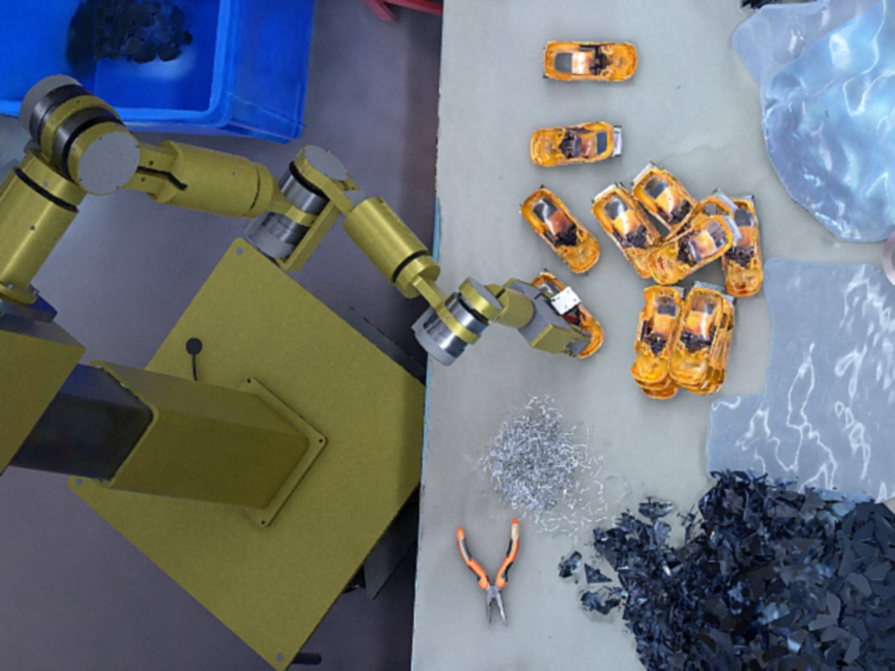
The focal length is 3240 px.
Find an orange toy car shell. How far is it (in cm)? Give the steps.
Location: (564, 55)
Edge pixels: (544, 60), (637, 61)
Size in pixels = sqrt((637 - 544)**2 + (61 - 60)**2) = 93 px
Real size ~ 13.2 cm
Depth = focal length * real size / size in pixels = 3240 * 13.2 / 93 = 459.9 cm
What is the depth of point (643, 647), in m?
4.425
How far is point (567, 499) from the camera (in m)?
4.499
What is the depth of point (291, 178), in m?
4.276
